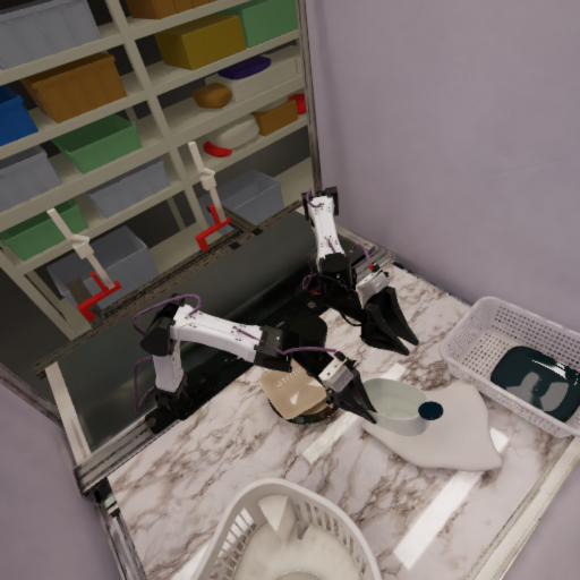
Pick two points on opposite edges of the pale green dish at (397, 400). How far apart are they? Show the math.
Real size ≈ 9.8 cm
Edge pixels: (391, 432), (407, 384)
Size in the image = √((407 − 391)² + (432 − 384)²) = 51 px
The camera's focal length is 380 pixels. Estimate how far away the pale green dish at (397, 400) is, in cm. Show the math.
Distance = focal length × real size ÷ size in the image = 380 × 9.8 ÷ 51 = 73.0 cm
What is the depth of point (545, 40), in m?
0.713
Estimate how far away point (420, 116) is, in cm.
101.1
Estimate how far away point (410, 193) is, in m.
1.181
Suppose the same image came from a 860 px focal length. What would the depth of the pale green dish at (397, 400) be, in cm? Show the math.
Distance = focal length × real size ÷ size in the image = 860 × 9.8 ÷ 51 = 165.3 cm
